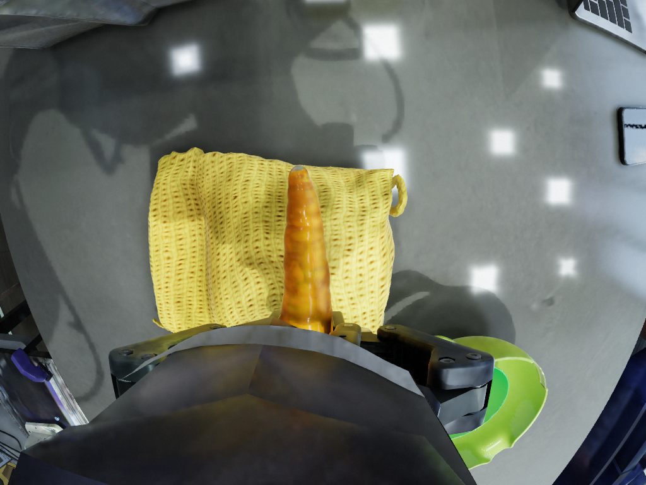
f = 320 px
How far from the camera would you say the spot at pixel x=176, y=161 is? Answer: Close to 0.229m.
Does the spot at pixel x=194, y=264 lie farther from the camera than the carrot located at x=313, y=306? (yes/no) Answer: Yes.
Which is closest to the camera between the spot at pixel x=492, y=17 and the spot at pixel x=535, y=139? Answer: The spot at pixel x=492, y=17 is closest.
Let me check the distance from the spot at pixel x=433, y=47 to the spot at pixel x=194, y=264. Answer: About 0.276m, straight-line.
